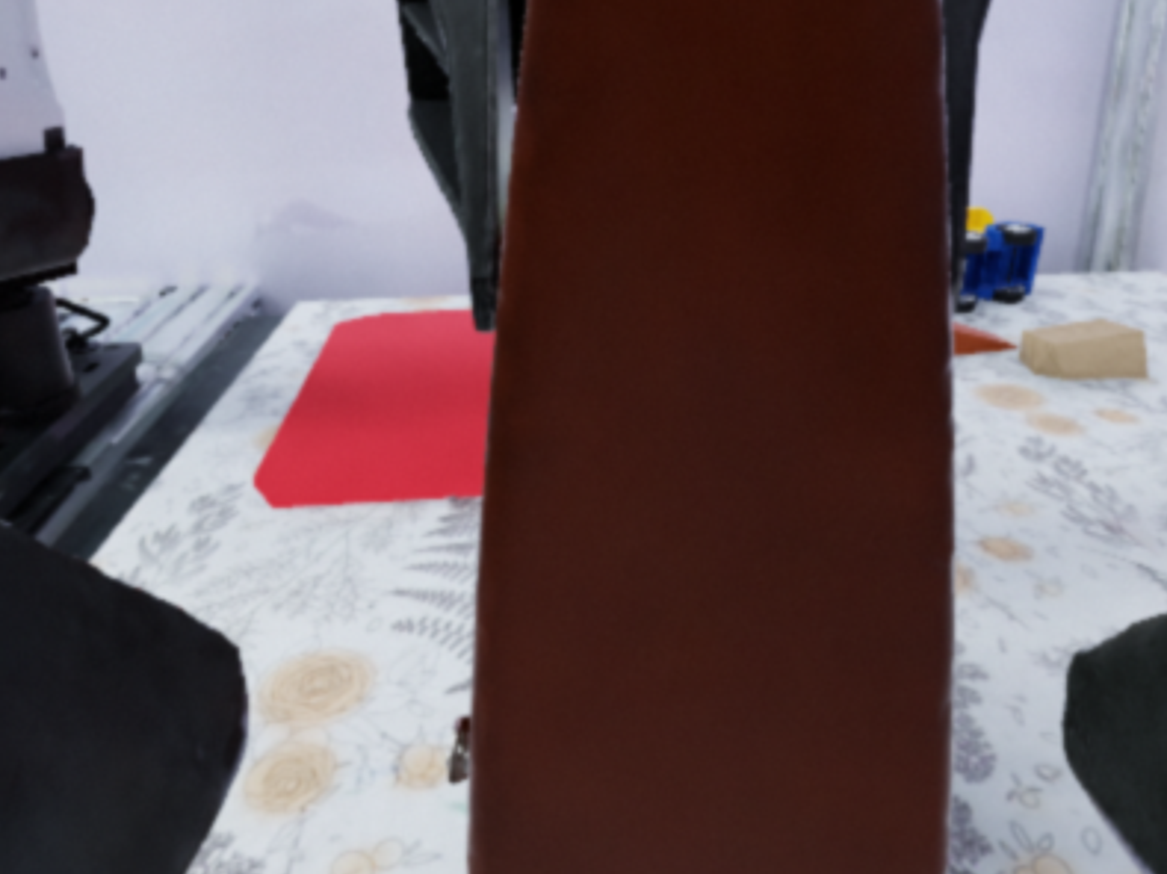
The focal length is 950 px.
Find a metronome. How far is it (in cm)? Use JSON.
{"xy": [760, 642], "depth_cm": 13.0}
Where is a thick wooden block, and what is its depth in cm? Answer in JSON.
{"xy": [1112, 341], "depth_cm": 56.4}
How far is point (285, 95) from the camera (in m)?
0.755
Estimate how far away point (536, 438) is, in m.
0.120
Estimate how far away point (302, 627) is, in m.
0.357
